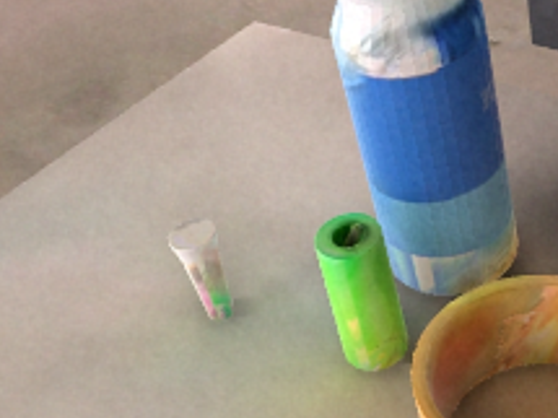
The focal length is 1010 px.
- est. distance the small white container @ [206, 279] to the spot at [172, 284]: 5.3 cm
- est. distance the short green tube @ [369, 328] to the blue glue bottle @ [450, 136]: 8.4 cm
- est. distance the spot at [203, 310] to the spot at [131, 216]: 9.5 cm
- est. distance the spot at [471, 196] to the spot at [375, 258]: 5.3 cm
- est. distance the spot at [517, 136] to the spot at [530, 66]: 141.4 cm
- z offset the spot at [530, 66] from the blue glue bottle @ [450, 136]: 148.5 cm
